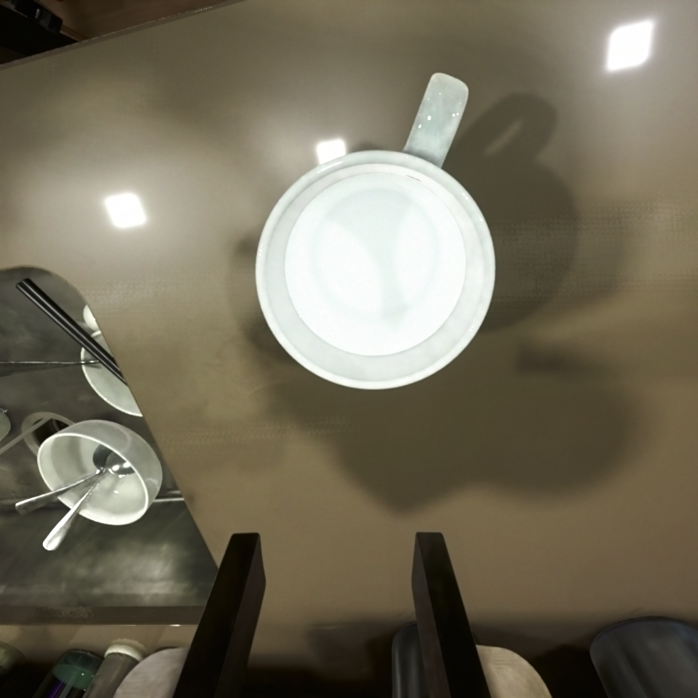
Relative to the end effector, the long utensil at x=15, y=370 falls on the left.
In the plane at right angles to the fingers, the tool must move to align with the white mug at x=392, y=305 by 2.3cm right and 5.3cm up.
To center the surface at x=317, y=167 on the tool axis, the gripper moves 0.8cm left and 10.6cm up.
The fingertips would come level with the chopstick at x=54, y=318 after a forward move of 26.4cm.
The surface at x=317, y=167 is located 12.1cm from the end effector's fingertips.
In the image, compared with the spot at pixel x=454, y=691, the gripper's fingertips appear higher.
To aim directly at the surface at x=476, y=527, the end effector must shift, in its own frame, down.
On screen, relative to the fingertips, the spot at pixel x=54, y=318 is higher.
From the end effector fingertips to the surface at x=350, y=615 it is 32.4cm.
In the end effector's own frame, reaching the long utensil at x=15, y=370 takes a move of 33.0cm left, 4.9cm down and 24.3cm forward.
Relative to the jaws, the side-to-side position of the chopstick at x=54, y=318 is 29.4cm left.
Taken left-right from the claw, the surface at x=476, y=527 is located 10.6cm right.
